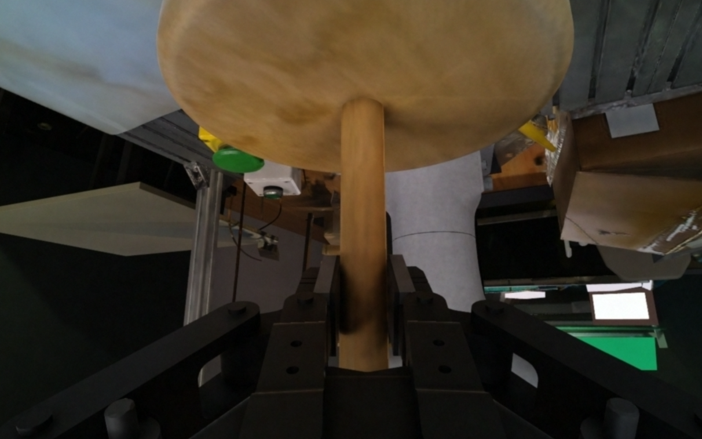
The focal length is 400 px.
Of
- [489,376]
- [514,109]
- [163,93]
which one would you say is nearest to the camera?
[489,376]

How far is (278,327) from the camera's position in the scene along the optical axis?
92 mm

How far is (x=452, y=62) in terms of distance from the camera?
0.138 metres

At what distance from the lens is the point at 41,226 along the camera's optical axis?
1.170 meters

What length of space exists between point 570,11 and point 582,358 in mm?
102

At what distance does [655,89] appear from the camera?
1.585ft

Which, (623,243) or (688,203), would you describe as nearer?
(688,203)

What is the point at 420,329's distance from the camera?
91 mm

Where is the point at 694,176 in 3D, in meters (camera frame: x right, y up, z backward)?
(0.781, 0.099, -0.913)

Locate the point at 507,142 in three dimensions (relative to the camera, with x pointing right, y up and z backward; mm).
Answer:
(229, 112, -586)

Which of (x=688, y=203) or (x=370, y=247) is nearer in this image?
(x=370, y=247)

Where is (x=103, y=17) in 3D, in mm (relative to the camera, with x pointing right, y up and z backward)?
(-225, 184, -366)

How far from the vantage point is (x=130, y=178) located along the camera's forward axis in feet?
3.105

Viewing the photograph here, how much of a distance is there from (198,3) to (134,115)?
1.601ft

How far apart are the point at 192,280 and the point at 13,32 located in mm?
401

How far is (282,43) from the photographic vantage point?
129mm

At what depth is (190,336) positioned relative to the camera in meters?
0.098

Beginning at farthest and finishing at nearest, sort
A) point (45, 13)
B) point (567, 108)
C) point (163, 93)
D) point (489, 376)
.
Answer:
point (567, 108), point (163, 93), point (45, 13), point (489, 376)

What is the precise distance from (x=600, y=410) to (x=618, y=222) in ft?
3.952

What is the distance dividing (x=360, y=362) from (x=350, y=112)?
0.307 feet

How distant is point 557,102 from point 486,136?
1.367 ft

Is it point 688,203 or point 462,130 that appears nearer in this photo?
point 462,130

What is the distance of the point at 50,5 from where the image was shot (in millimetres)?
352
